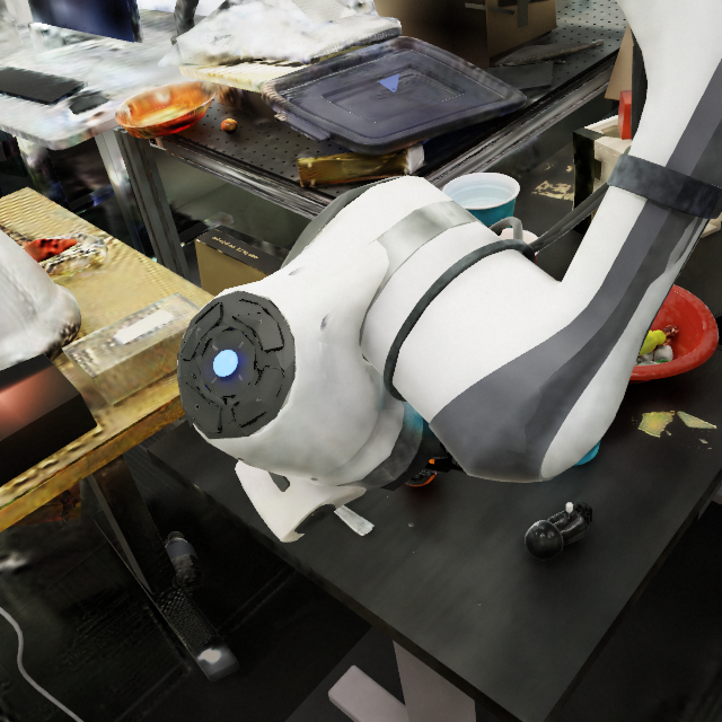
(1) Kindly provide the distance between the dark purple bin lid @ (424, 70) and the spot at pixel (670, 652). No need to be exact.
Solution: around 4 feet
(2) How far are the spot at pixel (499, 687) and the orange bowl @ (191, 100) from each other? No need to be exact.
Solution: around 4 feet
(3) What depth would a depth sensor at the camera report for the spot at pixel (670, 652)? No need to be exact.
Solution: around 4 feet
